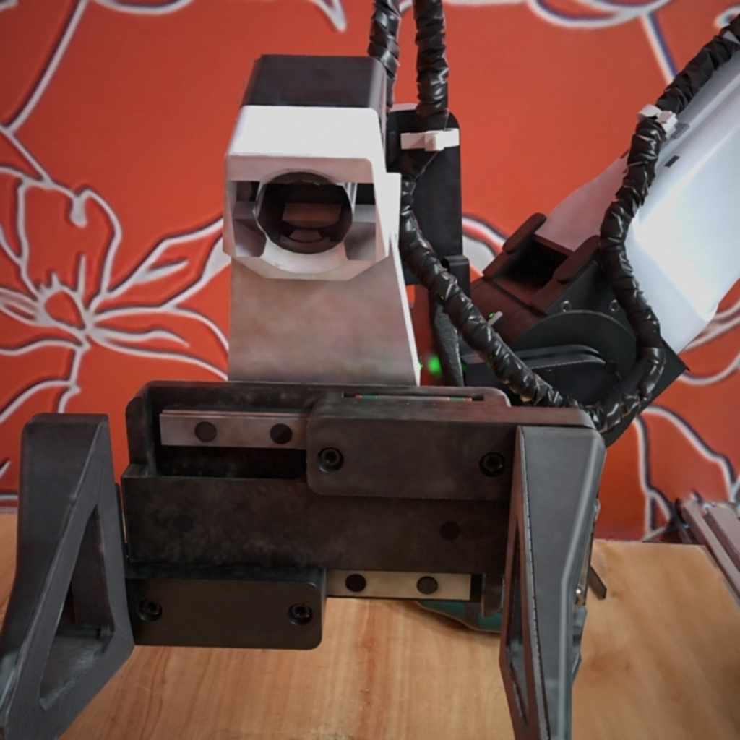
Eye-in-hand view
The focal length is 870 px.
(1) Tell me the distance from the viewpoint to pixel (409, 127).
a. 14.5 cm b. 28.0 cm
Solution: b.
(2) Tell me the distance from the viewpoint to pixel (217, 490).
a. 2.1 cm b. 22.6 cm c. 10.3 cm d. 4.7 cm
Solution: b.
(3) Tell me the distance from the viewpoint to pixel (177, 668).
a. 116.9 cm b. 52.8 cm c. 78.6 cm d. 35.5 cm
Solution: b.
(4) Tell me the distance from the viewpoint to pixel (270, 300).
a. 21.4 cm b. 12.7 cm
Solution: a.
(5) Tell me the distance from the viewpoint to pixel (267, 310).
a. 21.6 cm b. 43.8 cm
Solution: a.
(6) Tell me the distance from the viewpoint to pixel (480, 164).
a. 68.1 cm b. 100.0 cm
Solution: a.
